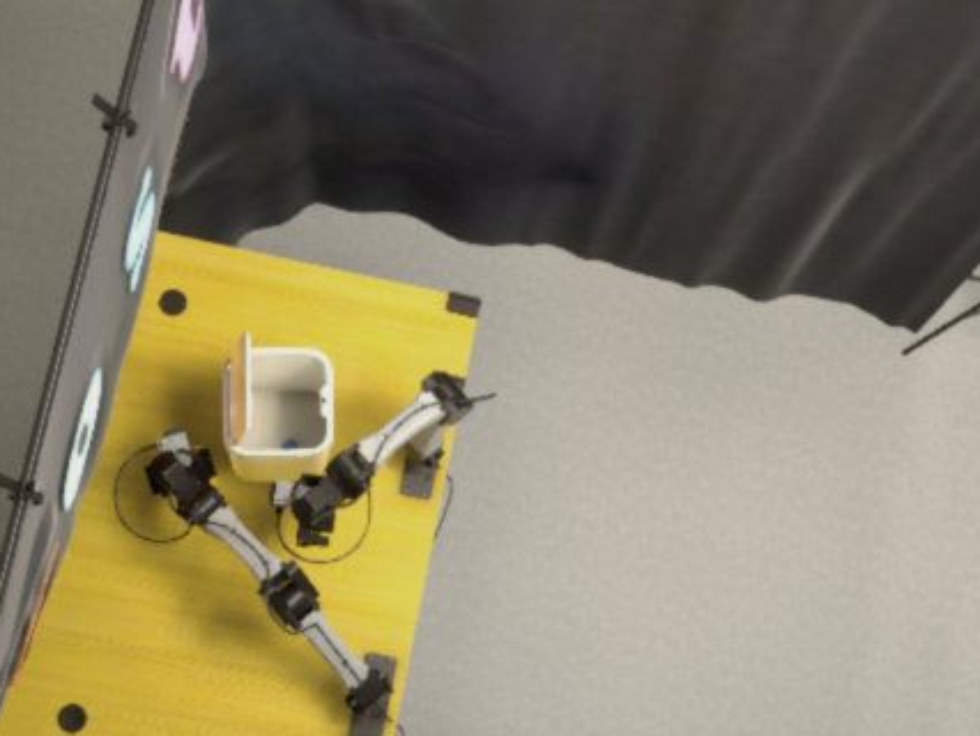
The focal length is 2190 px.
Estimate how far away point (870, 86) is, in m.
4.316
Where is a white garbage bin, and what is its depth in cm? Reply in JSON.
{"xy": [279, 408], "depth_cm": 463.5}
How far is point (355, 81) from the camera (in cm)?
473.1
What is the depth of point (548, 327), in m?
5.520
